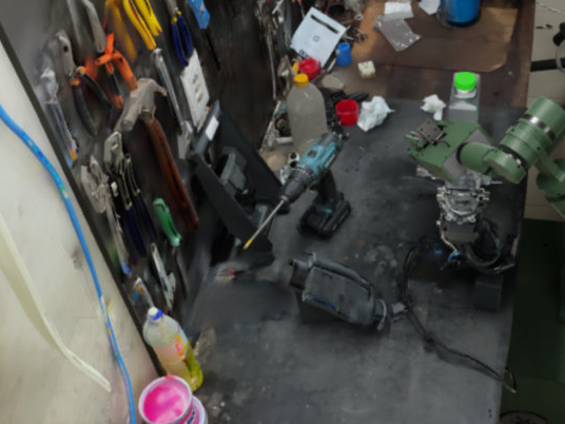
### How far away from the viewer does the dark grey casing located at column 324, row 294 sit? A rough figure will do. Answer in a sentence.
In this image, the depth of the dark grey casing located at column 324, row 294 is roughly 1.5m.

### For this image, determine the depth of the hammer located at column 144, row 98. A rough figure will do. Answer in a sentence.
The hammer located at column 144, row 98 is at a depth of 1.3m.

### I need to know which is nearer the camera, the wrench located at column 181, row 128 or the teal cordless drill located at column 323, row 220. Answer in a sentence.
Weighing the wrench located at column 181, row 128 against the teal cordless drill located at column 323, row 220 for camera distance, the nearer is the wrench.

